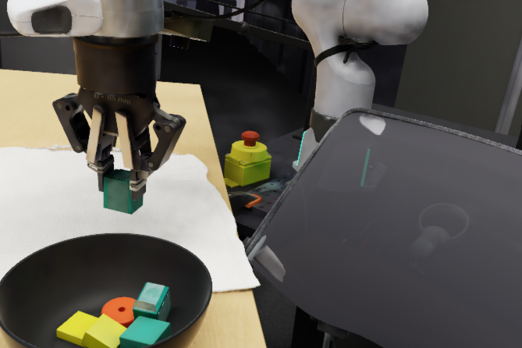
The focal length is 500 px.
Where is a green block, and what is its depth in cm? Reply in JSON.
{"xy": [122, 201], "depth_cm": 54.5}
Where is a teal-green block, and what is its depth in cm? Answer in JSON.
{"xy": [154, 302], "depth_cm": 44.8}
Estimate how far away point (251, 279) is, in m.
0.559
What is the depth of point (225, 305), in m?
0.519
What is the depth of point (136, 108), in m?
0.491
